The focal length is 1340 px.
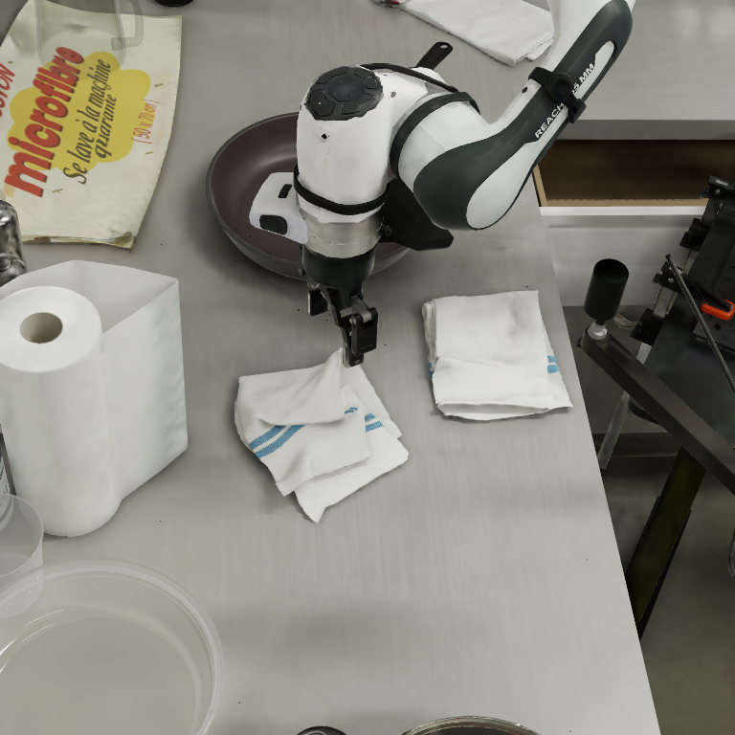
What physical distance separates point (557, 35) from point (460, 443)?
1.795 feet

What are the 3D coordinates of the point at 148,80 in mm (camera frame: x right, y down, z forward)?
(-324, -425, 1988)

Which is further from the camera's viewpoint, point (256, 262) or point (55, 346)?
point (256, 262)

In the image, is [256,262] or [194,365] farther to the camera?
[256,262]

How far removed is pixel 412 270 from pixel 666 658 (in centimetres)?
108.1

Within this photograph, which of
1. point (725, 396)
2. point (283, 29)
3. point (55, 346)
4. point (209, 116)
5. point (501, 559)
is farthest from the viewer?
point (283, 29)

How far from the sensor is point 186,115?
1953 millimetres

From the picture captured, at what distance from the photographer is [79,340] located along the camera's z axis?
1.292m

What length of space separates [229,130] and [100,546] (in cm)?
72.0

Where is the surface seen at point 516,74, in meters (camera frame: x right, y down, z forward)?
(0.230, -0.453, 2.070)

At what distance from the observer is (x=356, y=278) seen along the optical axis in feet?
4.465

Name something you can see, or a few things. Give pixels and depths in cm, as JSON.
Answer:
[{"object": "white folded towel", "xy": [476, 363], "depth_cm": 164.5}, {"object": "paper towel roll", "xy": [99, 414], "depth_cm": 135.9}]

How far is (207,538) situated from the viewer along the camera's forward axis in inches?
58.49

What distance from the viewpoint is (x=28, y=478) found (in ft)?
4.598

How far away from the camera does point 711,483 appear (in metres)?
2.742

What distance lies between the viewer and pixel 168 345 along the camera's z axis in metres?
1.405

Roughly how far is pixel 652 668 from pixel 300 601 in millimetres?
1214

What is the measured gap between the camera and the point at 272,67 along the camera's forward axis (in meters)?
2.040
